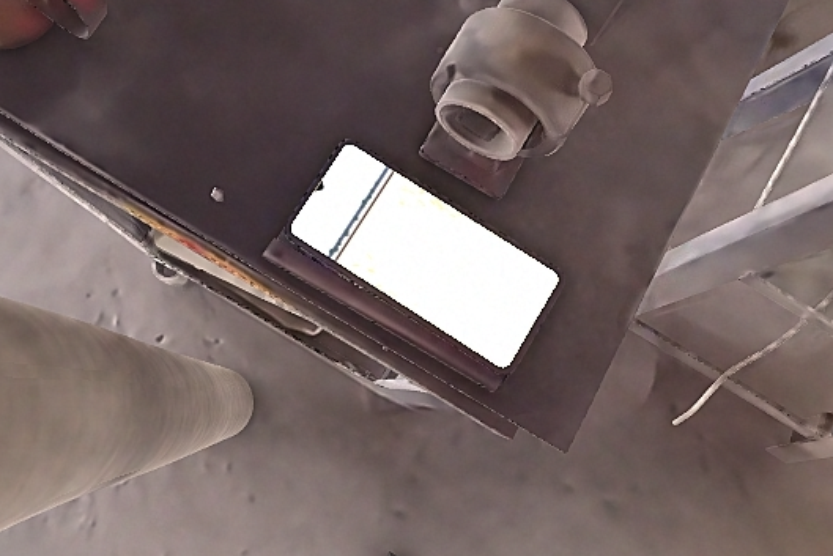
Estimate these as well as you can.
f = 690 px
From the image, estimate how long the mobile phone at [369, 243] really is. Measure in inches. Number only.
6.5
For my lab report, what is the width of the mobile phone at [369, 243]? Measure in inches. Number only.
3.5
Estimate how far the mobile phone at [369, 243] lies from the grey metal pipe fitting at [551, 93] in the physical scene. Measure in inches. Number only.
5.7
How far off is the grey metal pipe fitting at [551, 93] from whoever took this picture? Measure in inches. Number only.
12.9
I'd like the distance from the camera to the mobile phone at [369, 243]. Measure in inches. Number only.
16.7
